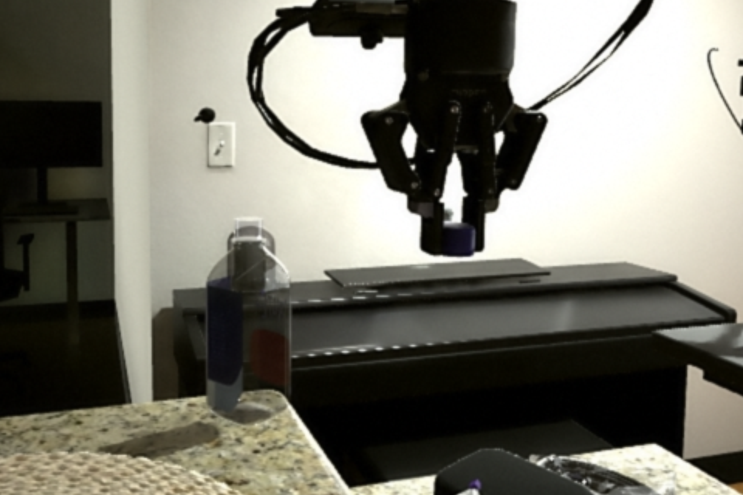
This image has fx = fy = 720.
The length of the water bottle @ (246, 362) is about 181mm.
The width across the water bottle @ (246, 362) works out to 75mm.
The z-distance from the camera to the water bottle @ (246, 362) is 619mm.
